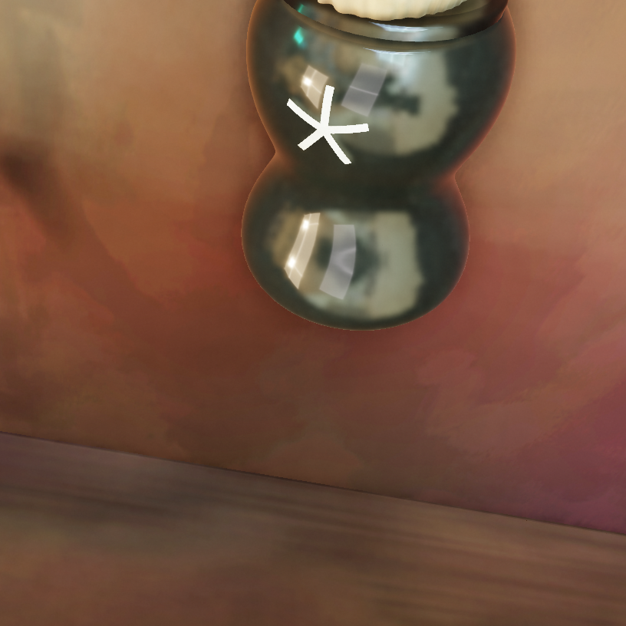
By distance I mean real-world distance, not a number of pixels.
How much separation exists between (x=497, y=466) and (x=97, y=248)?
4.27 inches

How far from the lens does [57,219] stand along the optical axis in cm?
16.4

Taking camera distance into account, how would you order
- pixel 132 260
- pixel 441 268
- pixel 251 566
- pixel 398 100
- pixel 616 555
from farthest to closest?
pixel 616 555
pixel 251 566
pixel 132 260
pixel 441 268
pixel 398 100

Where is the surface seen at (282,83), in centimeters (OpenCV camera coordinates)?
(-0.4, -2.7, 10.8)

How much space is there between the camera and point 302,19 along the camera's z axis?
10.5 cm

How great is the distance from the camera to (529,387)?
7.72 inches

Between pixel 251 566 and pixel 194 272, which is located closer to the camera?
pixel 194 272

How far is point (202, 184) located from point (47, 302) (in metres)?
0.044

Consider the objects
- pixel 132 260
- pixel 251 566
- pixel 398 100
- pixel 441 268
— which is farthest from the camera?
pixel 251 566

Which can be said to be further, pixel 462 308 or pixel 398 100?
pixel 462 308

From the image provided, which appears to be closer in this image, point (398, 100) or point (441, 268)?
point (398, 100)

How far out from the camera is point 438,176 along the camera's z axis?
4.61 inches

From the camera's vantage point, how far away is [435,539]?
0.715 ft

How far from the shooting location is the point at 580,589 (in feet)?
0.719

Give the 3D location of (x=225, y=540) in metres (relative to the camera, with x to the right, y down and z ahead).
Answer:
(-0.020, 0.051, 0.203)

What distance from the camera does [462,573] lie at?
0.214m

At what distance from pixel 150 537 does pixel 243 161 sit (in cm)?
9.0

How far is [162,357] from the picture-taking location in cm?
19.0

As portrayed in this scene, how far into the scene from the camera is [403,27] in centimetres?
10.3

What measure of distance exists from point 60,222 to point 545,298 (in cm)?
9.3

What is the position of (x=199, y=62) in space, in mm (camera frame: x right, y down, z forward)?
(-18, -39, 141)

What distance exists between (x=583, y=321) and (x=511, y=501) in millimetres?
65

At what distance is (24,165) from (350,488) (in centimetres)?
11.4
